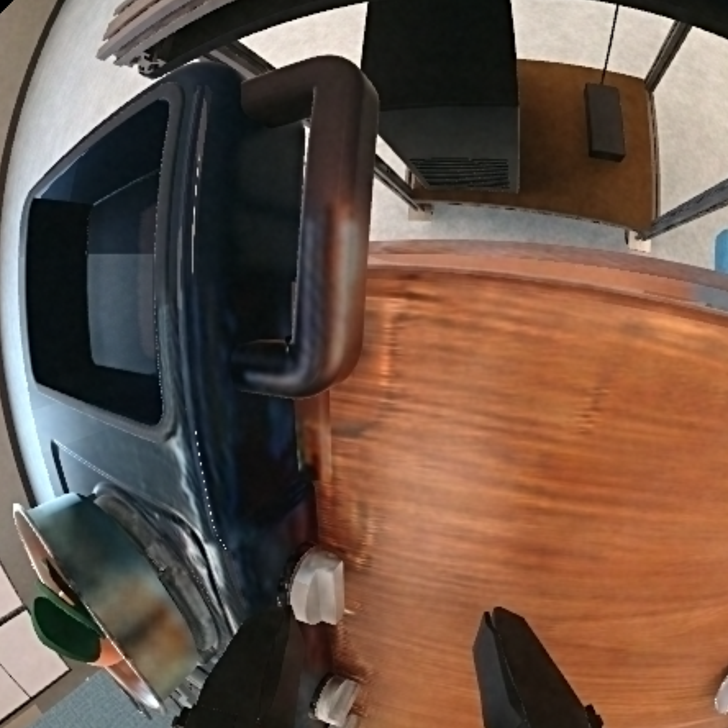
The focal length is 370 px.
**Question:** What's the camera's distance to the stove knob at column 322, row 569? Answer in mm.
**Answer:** 106 mm

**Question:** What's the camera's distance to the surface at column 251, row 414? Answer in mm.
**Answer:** 93 mm

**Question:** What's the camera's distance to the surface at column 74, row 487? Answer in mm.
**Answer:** 134 mm

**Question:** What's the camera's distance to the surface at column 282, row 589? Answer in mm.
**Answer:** 102 mm

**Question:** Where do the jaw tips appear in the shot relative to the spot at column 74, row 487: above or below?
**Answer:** Below

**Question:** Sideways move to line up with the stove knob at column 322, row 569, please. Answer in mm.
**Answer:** Left by 22 mm

